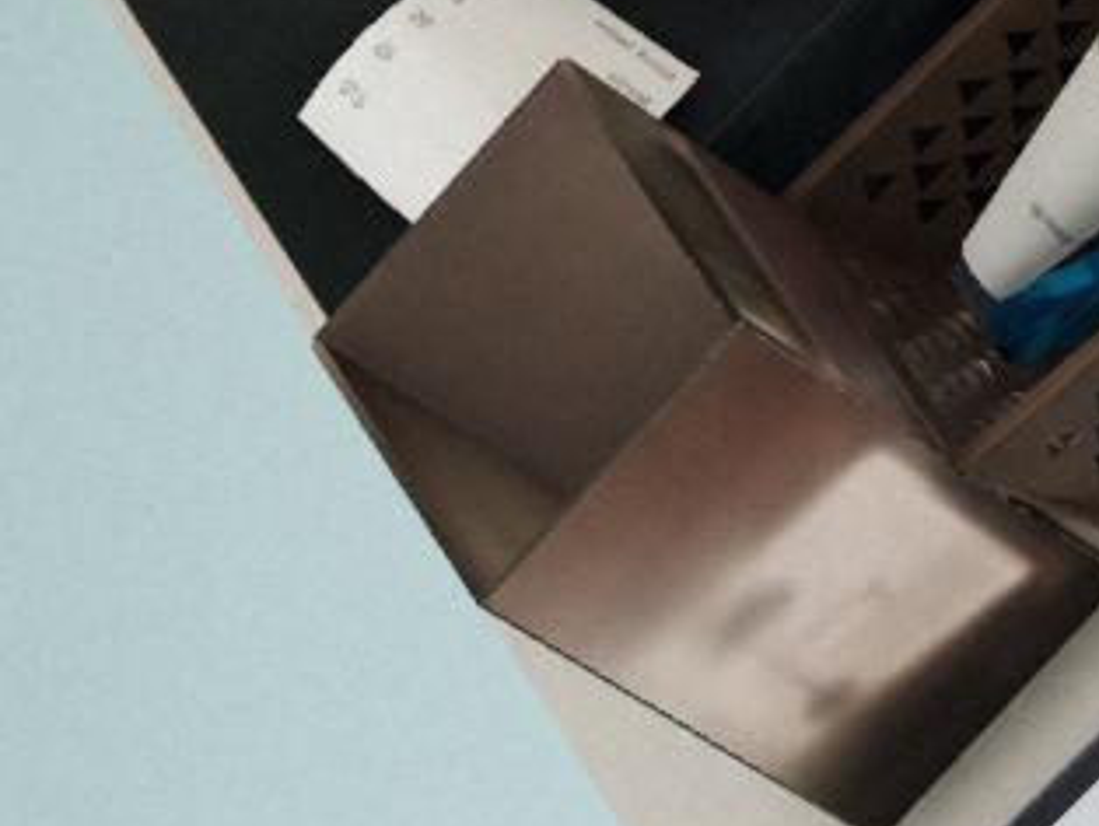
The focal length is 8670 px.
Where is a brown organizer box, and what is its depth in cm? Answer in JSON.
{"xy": [848, 624], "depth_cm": 197.4}
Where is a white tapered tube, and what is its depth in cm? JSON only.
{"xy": [1083, 176], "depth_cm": 199.5}
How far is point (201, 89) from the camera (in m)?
2.12
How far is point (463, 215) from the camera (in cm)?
198.0
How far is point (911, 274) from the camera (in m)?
2.05
